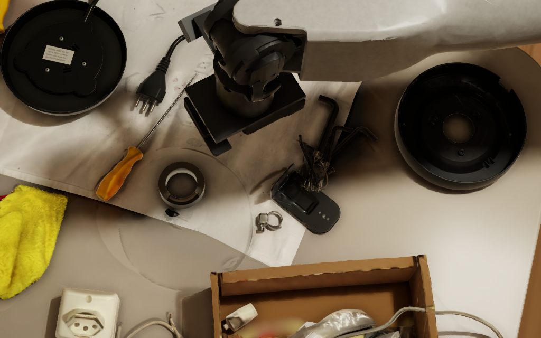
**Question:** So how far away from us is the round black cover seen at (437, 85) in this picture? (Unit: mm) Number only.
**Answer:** 1240

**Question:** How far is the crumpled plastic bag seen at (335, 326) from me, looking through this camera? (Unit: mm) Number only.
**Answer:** 1116

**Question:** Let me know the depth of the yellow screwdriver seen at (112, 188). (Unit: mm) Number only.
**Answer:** 1165

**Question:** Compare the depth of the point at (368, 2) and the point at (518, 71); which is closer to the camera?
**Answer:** point at (368, 2)

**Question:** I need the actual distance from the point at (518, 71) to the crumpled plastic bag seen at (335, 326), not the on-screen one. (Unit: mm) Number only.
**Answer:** 396

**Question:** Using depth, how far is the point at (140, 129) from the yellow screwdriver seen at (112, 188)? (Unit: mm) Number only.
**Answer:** 85

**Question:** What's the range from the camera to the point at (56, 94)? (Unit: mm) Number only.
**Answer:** 1192

